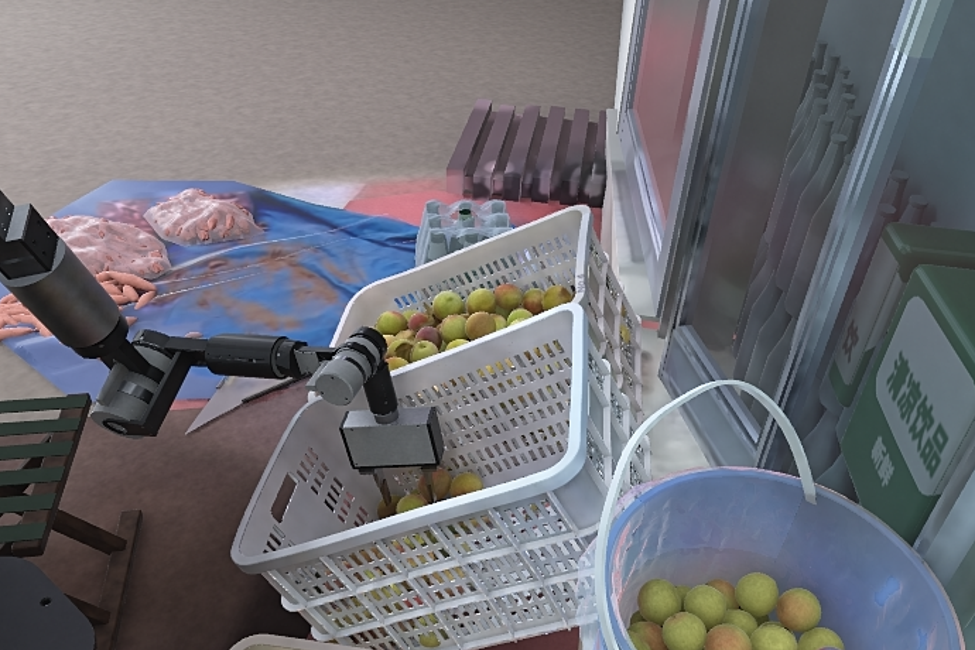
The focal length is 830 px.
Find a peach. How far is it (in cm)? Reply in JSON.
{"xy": [652, 601], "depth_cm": 89.3}
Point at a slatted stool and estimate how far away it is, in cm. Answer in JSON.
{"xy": [52, 457], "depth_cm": 116.9}
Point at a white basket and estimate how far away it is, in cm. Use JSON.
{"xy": [574, 481], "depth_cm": 96.4}
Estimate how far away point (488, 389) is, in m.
1.298
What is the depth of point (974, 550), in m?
0.815
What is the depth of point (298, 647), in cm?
107.4
